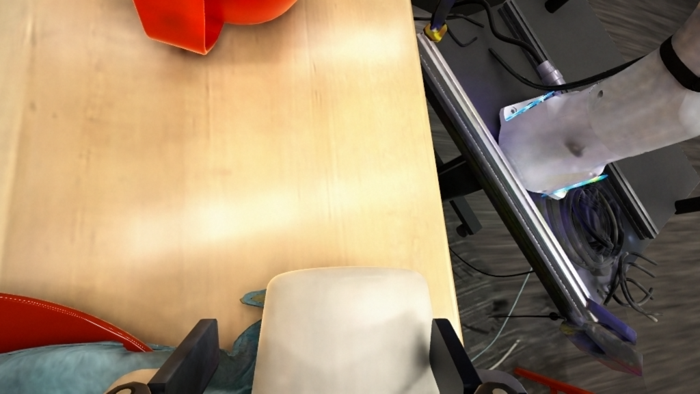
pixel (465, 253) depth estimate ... 144.5 centimetres
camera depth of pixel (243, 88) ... 22.2 centimetres
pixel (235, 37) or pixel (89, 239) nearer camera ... pixel (89, 239)
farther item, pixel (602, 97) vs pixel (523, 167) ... pixel (523, 167)
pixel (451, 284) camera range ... 24.5 centimetres
